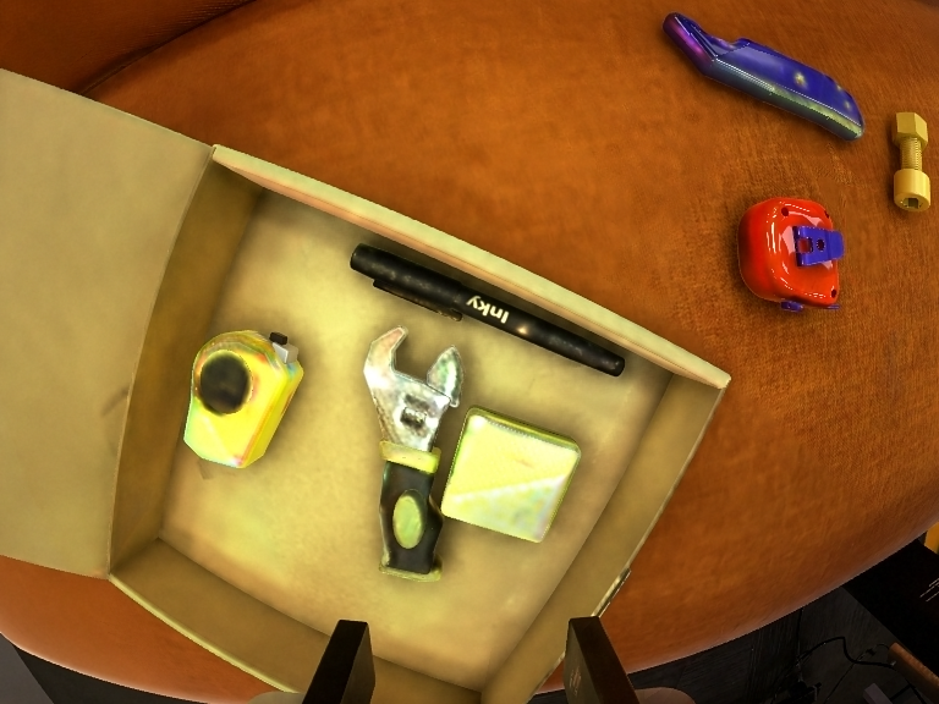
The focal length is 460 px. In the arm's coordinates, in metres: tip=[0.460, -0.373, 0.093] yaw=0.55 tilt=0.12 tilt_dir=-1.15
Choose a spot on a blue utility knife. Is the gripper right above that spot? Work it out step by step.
Blue utility knife: at (769, 72)
Spot straight below the gripper: (474, 482)
Error right in the image: about 0.164 m
Error up in the image: about 0.215 m
Image right, in the arm's axes = (cos(yaw), sin(yaw)) = (cos(0.55), sin(0.55)) = (0.853, 0.523)
Image up, in the arm's axes = (-sin(yaw), cos(yaw)) = (-0.523, 0.853)
Move = error right * image right + error up * image up = 0.164 * (0.853, 0.523) + 0.215 * (-0.523, 0.853) = (0.027, 0.269) m
Target = tip + move = (0.460, -0.373) + (0.027, 0.269) = (0.487, -0.104) m
Distance to move = sqrt(0.027^2 + 0.269^2) = 0.270 m
Lined up (within 0.02 m)? 0.270 >= 0.02, so no
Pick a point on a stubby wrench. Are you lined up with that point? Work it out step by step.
Stubby wrench: at (405, 401)
Spot straight below the gripper: (474, 482)
Error right in the image: about -0.031 m
Error up in the image: about 0.035 m
Image right, in the arm's axes = (cos(yaw), sin(yaw)) = (cos(0.55), sin(0.55)) = (0.853, 0.523)
Image up, in the arm's axes = (-sin(yaw), cos(yaw)) = (-0.523, 0.853)
Move = error right * image right + error up * image up = -0.031 * (0.853, 0.523) + 0.035 * (-0.523, 0.853) = (-0.045, 0.014) m
Target = tip + move = (0.460, -0.373) + (-0.045, 0.014) = (0.415, -0.359) m
Distance to move = sqrt((-0.045)^2 + 0.014^2) = 0.047 m
Lined up (within 0.02 m)? 0.047 >= 0.02, so no
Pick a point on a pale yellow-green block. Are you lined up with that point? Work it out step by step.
Pale yellow-green block: at (517, 500)
Spot straight below the gripper: (474, 482)
Error right in the image: about 0.019 m
Error up in the image: about -0.008 m
Image right, in the arm's axes = (cos(yaw), sin(yaw)) = (cos(0.55), sin(0.55)) = (0.853, 0.523)
Image up, in the arm's axes = (-sin(yaw), cos(yaw)) = (-0.523, 0.853)
Move = error right * image right + error up * image up = 0.019 * (0.853, 0.523) + (-0.008) * (-0.523, 0.853) = (0.020, 0.003) m
Target = tip + move = (0.460, -0.373) + (0.020, 0.003) = (0.480, -0.370) m
Distance to move = sqrt(0.020^2 + 0.003^2) = 0.02022 m
Lined up (within 0.02 m)? 0.02022 >= 0.02, so no
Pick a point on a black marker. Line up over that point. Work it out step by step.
Black marker: at (592, 351)
Spot straight below the gripper: (474, 482)
Error right in the image: about 0.053 m
Error up in the image: about 0.058 m
Image right, in the arm's axes = (cos(yaw), sin(yaw)) = (cos(0.55), sin(0.55)) = (0.853, 0.523)
Image up, in the arm's axes = (-sin(yaw), cos(yaw)) = (-0.523, 0.853)
Move = error right * image right + error up * image up = 0.053 * (0.853, 0.523) + 0.058 * (-0.523, 0.853) = (0.015, 0.077) m
Target = tip + move = (0.460, -0.373) + (0.015, 0.077) = (0.475, -0.296) m
Distance to move = sqrt(0.015^2 + 0.077^2) = 0.078 m
Already lined up (within 0.02 m)? 0.078 >= 0.02, so no
